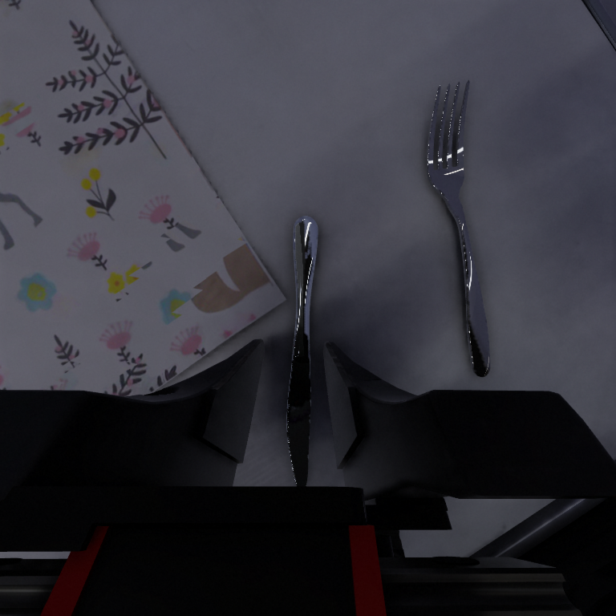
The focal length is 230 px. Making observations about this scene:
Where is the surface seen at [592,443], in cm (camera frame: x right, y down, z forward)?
(3.8, 1.8, 3.0)

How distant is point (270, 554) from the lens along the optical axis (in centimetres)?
2.3

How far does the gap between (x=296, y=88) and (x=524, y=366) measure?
0.850ft

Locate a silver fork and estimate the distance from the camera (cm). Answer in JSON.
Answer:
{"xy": [476, 329], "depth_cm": 15.5}

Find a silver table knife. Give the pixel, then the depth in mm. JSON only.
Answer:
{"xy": [301, 437], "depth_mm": 157}

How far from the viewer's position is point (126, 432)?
4.0 centimetres

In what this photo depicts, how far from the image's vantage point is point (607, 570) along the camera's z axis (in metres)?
0.139

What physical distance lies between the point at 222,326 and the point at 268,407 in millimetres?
65

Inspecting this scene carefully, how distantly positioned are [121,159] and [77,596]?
0.723 ft

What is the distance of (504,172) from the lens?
164 millimetres

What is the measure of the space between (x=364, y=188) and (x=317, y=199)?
35 millimetres

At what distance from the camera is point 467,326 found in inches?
6.15

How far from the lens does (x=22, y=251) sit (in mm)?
159

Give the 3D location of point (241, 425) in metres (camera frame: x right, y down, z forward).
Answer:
(-0.030, 0.054, 0.104)

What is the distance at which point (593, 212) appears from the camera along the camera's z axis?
164 mm

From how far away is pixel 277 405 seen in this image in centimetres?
16.0
